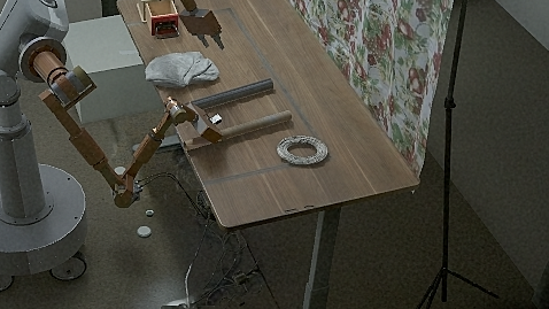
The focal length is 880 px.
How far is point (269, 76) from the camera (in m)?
3.51
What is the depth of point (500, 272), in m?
3.96
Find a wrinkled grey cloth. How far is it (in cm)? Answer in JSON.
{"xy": [177, 74], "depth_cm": 341.4}
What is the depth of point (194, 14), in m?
3.16
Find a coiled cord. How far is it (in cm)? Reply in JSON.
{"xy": [299, 139], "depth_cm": 320.5}
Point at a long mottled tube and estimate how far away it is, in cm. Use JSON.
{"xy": [254, 125], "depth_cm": 322.1}
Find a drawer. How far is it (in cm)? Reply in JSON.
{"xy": [167, 10], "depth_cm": 375.8}
